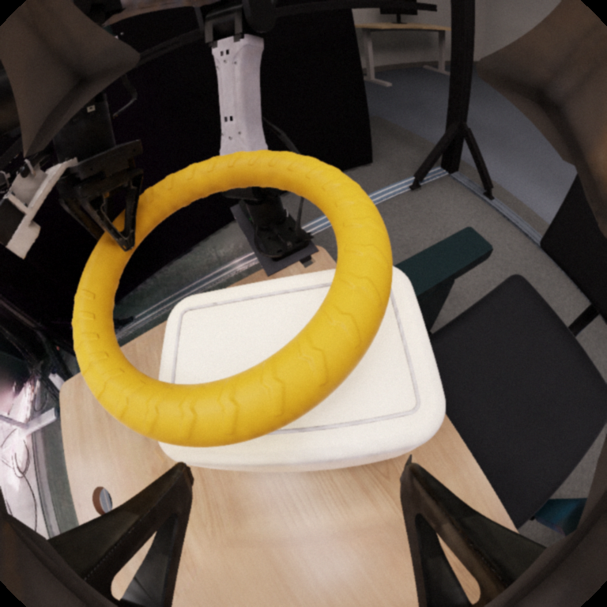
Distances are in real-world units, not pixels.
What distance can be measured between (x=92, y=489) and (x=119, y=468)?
0.08 meters

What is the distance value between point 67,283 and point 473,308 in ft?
5.31

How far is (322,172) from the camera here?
225mm

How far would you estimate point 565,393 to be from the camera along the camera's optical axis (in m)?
0.39

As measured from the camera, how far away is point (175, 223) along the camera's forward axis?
125.3 cm

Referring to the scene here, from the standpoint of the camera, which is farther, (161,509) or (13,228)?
(13,228)

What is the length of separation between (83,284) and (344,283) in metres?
0.22

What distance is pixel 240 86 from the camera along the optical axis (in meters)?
0.30

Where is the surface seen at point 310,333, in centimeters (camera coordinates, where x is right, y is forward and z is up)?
(0.4, 15.4, -1.7)

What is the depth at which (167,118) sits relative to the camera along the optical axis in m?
0.92

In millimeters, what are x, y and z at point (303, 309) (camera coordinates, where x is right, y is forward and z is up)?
(0, 237, -5)

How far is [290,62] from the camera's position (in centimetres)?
96.9

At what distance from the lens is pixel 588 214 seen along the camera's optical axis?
13.42 inches

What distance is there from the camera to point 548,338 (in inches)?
18.07

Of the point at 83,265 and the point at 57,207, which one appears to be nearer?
the point at 57,207

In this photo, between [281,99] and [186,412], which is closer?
[186,412]

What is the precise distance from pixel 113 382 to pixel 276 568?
28.6 centimetres
